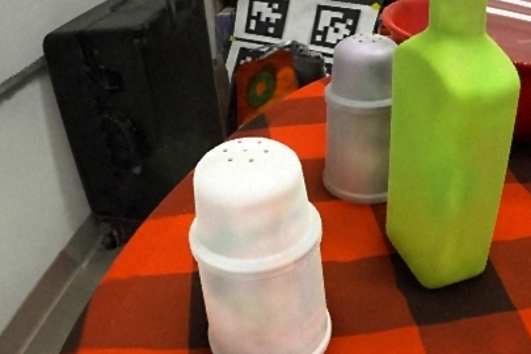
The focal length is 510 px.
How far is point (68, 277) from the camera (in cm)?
127.8
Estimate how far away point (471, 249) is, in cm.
17.6
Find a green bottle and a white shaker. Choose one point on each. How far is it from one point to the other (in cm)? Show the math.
Green bottle: at (467, 118), depth ≈ 14.2 cm
White shaker: at (265, 194), depth ≈ 12.4 cm
Difference across the image ≈ 6.3 cm
Depth difference = 14.2 - 12.4 = 1.8 cm
Straight-line distance = √(difference across the image² + depth difference²) = √(6.3² + 1.8²) = 6.6 cm
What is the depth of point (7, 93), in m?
0.99
